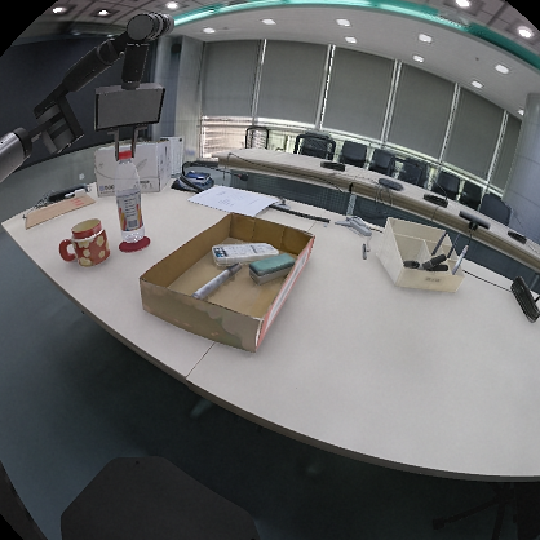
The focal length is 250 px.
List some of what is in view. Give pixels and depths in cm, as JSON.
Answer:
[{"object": "green board eraser", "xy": [264, 270], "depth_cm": 49.1}, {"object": "cardboard tray", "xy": [247, 321], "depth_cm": 33.1}, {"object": "clear water bottle", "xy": [128, 207], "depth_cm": 51.6}, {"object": "beige box", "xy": [405, 248], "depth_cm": 61.0}, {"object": "white paper sheet", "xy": [230, 195], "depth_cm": 94.3}]

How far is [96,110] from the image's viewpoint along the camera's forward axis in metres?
0.326

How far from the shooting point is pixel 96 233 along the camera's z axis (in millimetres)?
486

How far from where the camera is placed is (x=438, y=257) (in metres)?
0.502

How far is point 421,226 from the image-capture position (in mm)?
632

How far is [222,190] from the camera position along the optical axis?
98.8cm

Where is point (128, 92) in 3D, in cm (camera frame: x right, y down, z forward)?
(-27.1, -34.1, 34.0)

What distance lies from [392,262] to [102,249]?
0.720 metres

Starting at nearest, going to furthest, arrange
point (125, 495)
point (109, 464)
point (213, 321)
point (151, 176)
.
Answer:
point (213, 321), point (125, 495), point (109, 464), point (151, 176)

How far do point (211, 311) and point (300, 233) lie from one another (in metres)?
0.329

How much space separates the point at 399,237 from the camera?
59.2 centimetres

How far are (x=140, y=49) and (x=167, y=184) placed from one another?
0.889m

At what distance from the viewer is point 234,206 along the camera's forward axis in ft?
2.842

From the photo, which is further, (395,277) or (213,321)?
(395,277)

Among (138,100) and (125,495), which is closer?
(138,100)

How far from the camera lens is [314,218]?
0.847m

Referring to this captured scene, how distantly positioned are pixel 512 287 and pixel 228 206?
1.125 meters

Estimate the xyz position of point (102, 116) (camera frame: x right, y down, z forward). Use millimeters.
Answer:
(-326, -301, 347)
